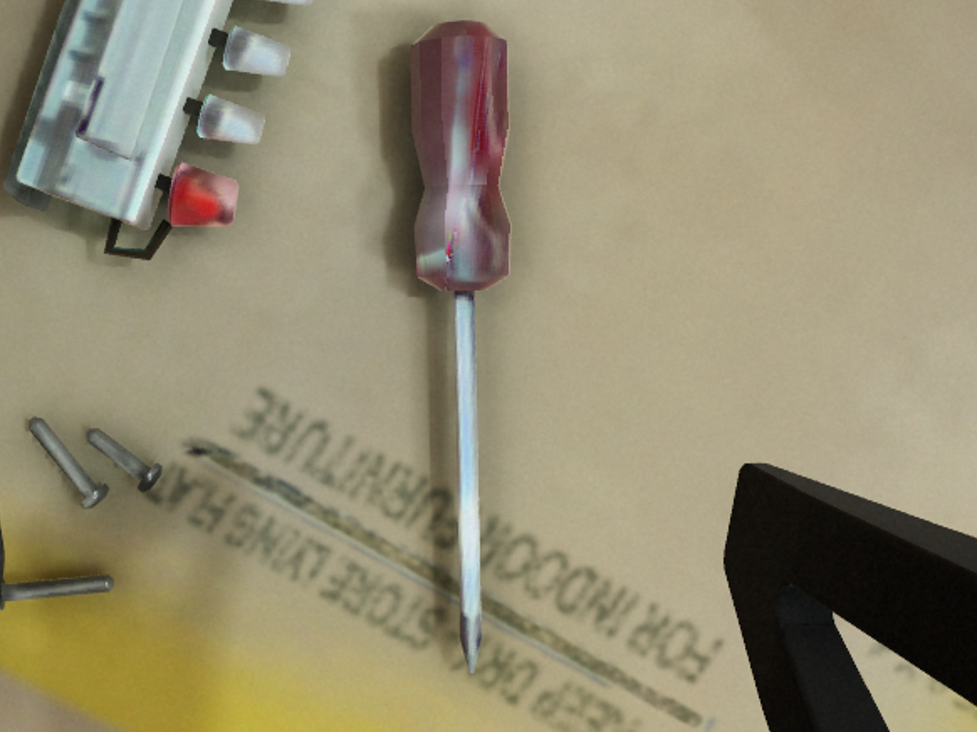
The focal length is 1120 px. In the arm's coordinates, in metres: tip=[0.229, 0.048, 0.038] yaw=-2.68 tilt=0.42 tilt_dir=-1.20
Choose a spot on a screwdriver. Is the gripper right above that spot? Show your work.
Screwdriver: pixel (455, 214)
Where the gripper would land: (324, 405)
Error right in the image ≈ 0.026 m
Error up in the image ≈ 0.041 m
Image right, in the arm's axes = (cos(yaw), sin(yaw)) = (cos(-2.68), sin(-2.68)) = (-0.895, -0.445)
Image up, in the arm's axes = (-sin(yaw), cos(yaw)) = (0.445, -0.895)
Move = error right · image right + error up · image up = 0.026 · (-0.895, -0.445) + 0.041 · (0.445, -0.895) = (-0.005, -0.048) m
Goal = tip + move = (0.229, 0.048) + (-0.005, -0.048) = (0.224, 0.000) m
Length of the move = √((-0.005)² + (-0.048)²) = 0.048 m
Lined up (within 0.02 m)? 0.048 ≥ 0.02, so no
